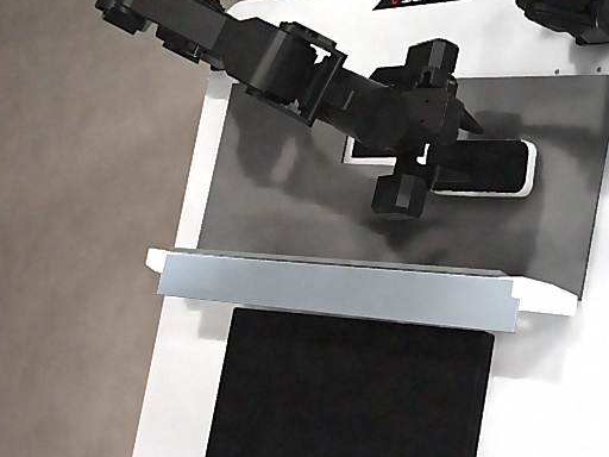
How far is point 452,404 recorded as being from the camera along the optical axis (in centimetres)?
121.2

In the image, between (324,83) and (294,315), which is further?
(294,315)

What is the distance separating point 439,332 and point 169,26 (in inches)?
17.07

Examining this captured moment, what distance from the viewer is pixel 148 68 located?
2899mm

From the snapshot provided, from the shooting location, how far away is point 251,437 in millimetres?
1383

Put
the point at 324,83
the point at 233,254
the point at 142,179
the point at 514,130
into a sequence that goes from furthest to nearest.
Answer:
the point at 142,179 > the point at 233,254 > the point at 514,130 > the point at 324,83

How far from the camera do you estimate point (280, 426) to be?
1358mm

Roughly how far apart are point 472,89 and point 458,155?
10.1 cm

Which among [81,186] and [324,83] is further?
[81,186]

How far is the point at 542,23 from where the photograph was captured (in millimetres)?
1153

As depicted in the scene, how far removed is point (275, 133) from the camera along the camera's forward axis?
1504 mm

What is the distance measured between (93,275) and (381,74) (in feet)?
5.167

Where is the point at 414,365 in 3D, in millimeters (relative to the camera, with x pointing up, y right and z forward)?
(-152, 121, 1256)

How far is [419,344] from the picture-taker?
1258 mm

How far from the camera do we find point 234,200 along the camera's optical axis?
1524mm

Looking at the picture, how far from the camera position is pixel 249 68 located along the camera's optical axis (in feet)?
3.516

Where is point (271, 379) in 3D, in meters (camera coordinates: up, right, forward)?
(-0.182, -0.039, 1.385)

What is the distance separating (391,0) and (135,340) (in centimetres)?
144.5

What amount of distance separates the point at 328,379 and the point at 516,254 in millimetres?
270

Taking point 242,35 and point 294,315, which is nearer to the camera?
point 242,35

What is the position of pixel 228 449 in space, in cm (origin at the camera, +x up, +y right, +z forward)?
(-27.0, -9.2, 140.2)

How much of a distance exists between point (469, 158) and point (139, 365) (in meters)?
1.558

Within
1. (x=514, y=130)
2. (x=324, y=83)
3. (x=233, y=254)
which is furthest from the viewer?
(x=233, y=254)
